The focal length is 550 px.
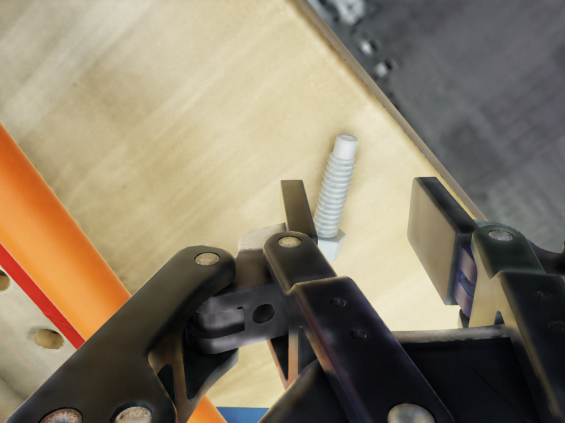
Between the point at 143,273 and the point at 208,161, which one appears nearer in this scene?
the point at 208,161

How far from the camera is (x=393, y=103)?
1.019 m

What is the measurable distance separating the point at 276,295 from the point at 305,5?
12.9cm

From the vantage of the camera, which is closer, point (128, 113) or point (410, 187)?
point (128, 113)

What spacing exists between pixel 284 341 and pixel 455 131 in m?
1.004

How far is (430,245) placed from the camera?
0.151 meters

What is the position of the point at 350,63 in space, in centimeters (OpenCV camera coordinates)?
(2.6, -5.7, 21.1)

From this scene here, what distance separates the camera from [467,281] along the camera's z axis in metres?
0.135

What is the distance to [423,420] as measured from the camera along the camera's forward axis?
2.77 inches

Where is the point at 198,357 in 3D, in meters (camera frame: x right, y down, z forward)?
(-0.019, 0.032, 0.121)

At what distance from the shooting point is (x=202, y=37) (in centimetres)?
19.1

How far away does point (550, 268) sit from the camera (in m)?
0.123

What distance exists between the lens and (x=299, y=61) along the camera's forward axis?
19.7cm

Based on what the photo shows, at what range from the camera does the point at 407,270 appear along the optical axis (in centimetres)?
25.3

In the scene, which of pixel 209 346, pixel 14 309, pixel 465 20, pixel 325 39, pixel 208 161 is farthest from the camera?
pixel 465 20

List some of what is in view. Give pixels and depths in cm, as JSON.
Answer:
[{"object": "small grey bolt", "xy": [344, 170], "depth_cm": 21.0}]

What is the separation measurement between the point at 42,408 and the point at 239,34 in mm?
146

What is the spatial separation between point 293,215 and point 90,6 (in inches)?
4.23
